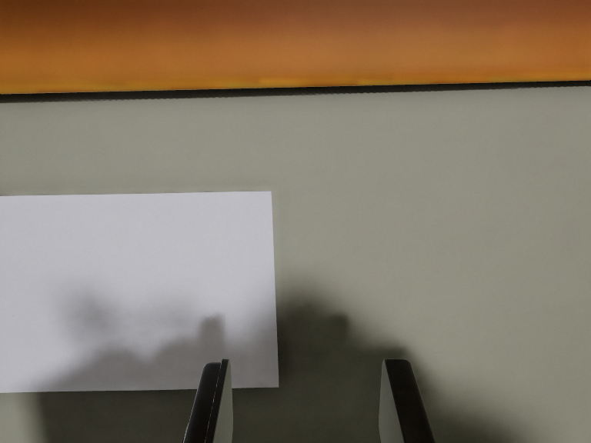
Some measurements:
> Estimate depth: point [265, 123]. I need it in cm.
~16.6 centimetres
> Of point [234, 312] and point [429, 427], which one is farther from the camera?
point [234, 312]
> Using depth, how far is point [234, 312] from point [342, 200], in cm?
~5.2 centimetres
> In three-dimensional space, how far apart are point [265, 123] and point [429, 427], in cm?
~9.6 centimetres
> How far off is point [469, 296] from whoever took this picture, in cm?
~18.5 centimetres
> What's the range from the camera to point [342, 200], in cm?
~17.4 centimetres
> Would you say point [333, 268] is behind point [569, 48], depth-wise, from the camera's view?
yep
